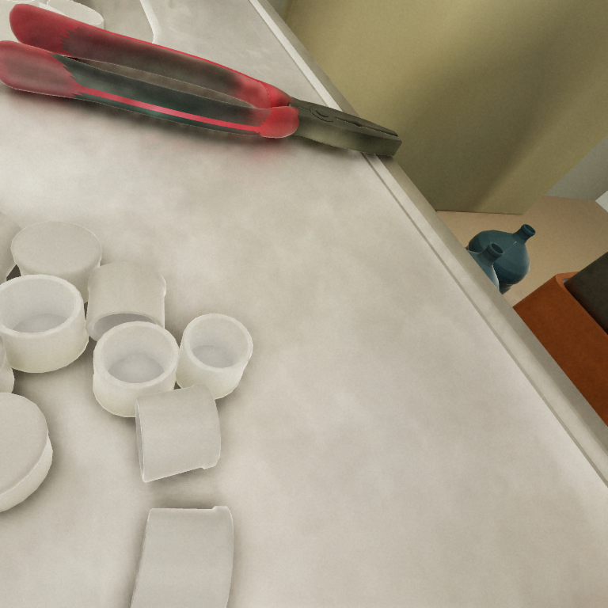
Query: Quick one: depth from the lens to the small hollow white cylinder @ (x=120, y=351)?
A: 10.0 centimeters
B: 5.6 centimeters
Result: A
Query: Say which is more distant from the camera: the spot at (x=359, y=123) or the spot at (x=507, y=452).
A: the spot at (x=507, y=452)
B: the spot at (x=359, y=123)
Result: B
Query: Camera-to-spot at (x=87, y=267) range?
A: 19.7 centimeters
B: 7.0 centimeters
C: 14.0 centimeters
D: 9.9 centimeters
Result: D
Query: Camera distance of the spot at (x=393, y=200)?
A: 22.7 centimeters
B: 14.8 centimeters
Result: A
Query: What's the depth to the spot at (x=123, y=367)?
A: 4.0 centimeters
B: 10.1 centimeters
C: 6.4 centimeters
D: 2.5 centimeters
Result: B
